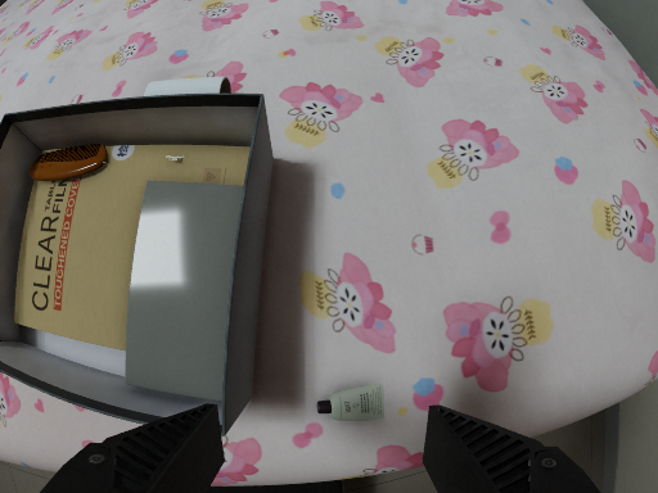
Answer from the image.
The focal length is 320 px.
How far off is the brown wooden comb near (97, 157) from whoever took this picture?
25.3 centimeters.

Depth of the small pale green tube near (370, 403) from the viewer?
25.9 centimeters.

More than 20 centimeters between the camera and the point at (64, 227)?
Yep.

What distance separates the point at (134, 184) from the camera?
26.3 centimeters.

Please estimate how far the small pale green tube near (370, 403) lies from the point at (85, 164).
36.4 centimeters.

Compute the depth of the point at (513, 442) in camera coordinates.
7.0 centimeters.

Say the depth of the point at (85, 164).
24.8 centimeters.

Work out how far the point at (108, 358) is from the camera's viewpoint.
25.3 centimeters.

